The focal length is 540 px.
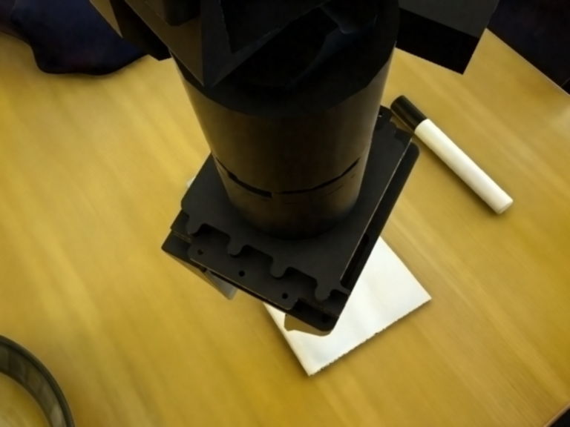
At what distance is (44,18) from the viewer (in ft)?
1.615

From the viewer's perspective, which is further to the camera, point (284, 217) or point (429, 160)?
point (429, 160)

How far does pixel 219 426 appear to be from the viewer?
37.0 cm

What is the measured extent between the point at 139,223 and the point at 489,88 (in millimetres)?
367

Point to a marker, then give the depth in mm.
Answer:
(466, 165), 472 mm

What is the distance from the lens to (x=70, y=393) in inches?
14.85

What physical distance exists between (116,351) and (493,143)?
379 mm

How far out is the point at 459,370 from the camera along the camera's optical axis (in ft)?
1.304

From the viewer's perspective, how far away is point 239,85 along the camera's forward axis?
4.91 inches

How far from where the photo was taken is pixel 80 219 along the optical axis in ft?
1.469

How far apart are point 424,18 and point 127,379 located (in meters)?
0.309

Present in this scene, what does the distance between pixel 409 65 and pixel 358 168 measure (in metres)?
0.416

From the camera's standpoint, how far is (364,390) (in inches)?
15.24

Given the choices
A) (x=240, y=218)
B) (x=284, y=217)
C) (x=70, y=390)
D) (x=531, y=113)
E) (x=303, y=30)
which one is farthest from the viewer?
(x=531, y=113)

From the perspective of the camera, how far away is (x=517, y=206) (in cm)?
47.3

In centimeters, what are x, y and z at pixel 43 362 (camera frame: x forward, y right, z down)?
(38.7, -17.4, 10.7)

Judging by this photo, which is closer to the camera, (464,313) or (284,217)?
(284,217)

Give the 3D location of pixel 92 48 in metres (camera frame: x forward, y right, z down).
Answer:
(0.503, -0.180, -0.154)
